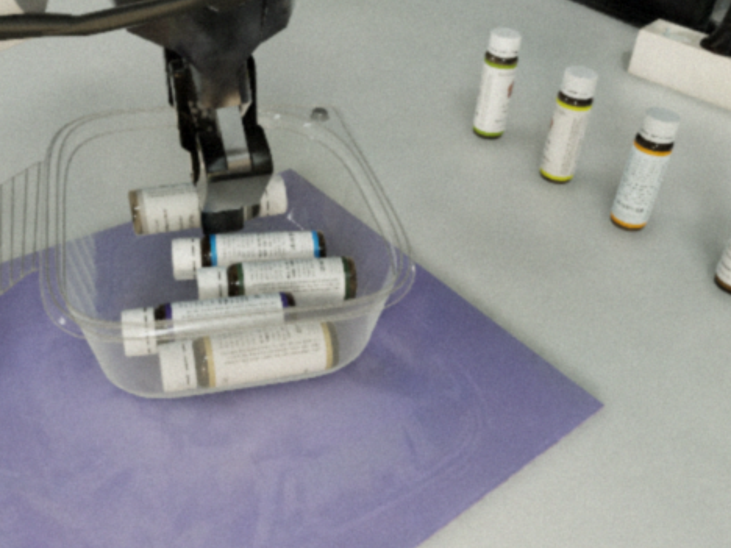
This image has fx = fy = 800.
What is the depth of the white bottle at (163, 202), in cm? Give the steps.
Real size: about 2.3 cm
Opposite edges: (161, 186), (167, 230)
Apparent size = sqrt((167 - 161)^2 + (230 - 186)^2) = 44 px
Depth = focal length * real size / apparent size = 800 * 2.3 / 44 = 41.8 cm
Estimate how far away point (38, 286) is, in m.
0.406
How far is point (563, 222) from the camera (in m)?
0.518
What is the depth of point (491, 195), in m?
0.533
